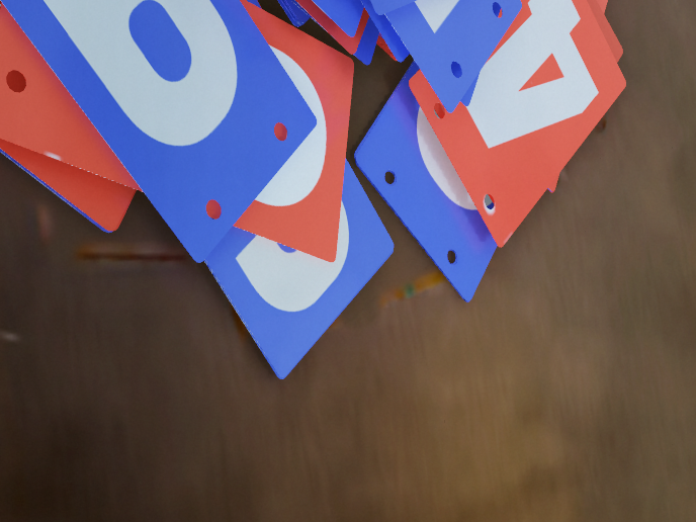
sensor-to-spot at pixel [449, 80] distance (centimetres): 44.4
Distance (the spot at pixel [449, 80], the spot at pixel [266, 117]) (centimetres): 7.2
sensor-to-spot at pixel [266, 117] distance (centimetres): 41.5
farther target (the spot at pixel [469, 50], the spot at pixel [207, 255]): spot at pixel [469, 50]
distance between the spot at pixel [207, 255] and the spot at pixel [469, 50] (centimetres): 13.6
